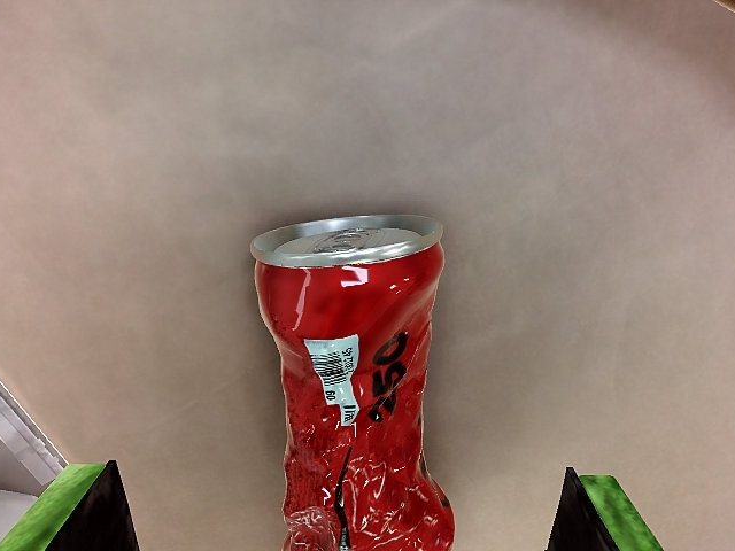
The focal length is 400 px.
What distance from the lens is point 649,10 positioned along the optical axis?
12.6 centimetres

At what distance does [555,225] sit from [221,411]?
5.55 inches

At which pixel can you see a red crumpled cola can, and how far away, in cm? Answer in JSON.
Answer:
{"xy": [358, 279], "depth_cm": 8.7}

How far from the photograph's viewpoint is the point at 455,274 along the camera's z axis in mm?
143

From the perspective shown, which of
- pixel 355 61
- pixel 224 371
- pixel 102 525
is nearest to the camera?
pixel 102 525

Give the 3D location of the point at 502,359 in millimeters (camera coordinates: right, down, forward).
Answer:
(51, 32, 150)

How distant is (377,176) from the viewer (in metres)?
0.14

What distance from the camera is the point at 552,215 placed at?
139 mm

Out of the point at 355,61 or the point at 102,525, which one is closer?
the point at 102,525

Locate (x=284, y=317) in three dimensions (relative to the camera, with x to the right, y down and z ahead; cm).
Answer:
(-1.9, 1.0, 9.1)

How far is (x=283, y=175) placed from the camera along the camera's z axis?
13.4cm

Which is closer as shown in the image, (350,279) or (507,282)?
(350,279)

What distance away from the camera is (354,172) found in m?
0.14

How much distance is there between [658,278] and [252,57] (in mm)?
161

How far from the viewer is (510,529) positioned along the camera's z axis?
166 millimetres

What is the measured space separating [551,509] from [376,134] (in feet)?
0.54

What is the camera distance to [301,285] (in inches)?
3.49

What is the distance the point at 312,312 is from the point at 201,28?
0.10 m
